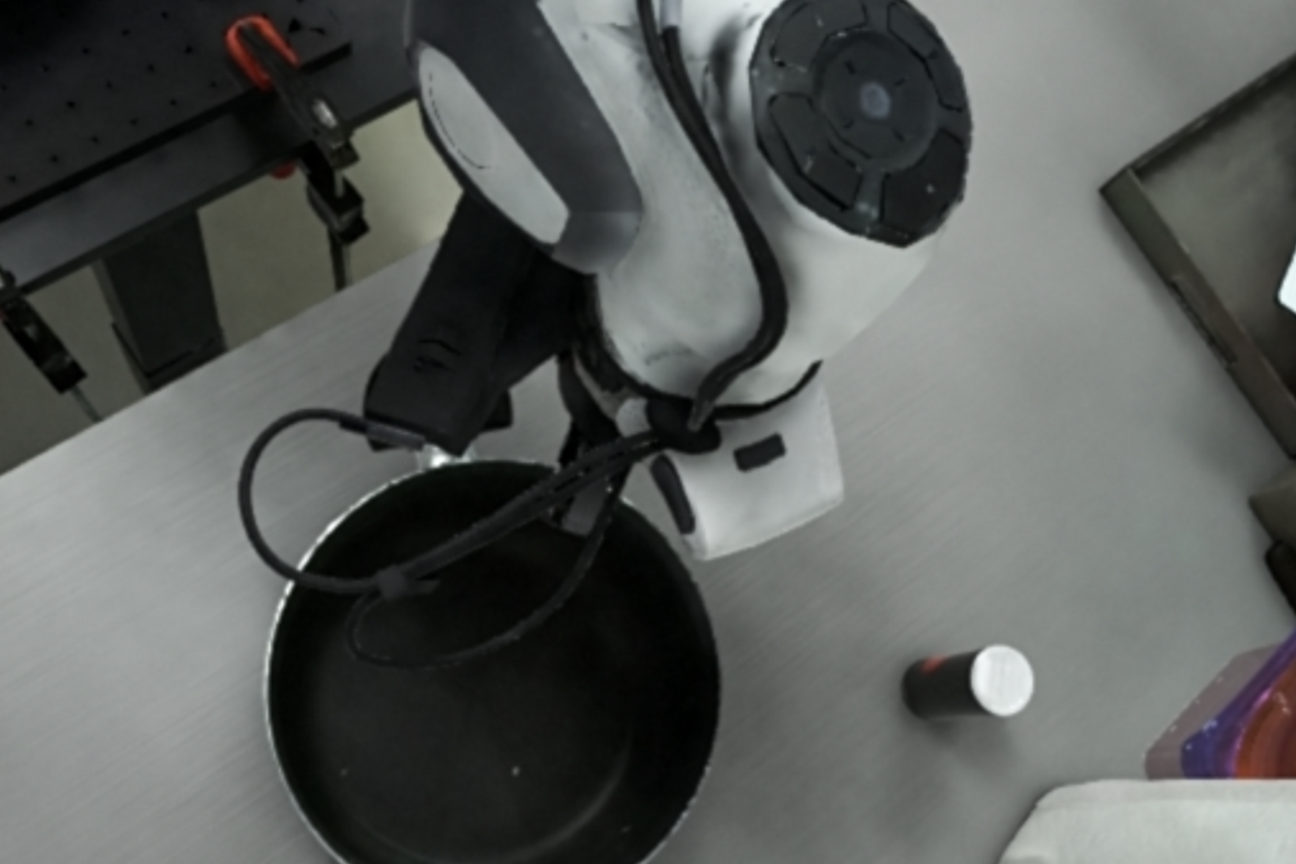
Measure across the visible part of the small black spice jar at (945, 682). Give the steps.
True size ≈ 3.8 cm
Edge pixels: (941, 657), (952, 717)
Size in the image = sqrt((952 - 941)^2 + (717 - 657)^2) = 61 px
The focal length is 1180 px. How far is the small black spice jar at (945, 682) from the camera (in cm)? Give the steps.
Distance from the camera = focal length * true size / size in the image = 1180 * 3.8 / 61 = 73.5 cm
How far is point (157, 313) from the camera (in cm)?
100.1
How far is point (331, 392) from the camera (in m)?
0.73
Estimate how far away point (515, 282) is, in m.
0.45
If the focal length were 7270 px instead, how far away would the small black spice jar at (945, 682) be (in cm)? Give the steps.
Distance from the camera = focal length * true size / size in the image = 7270 * 3.8 / 61 = 452.9 cm
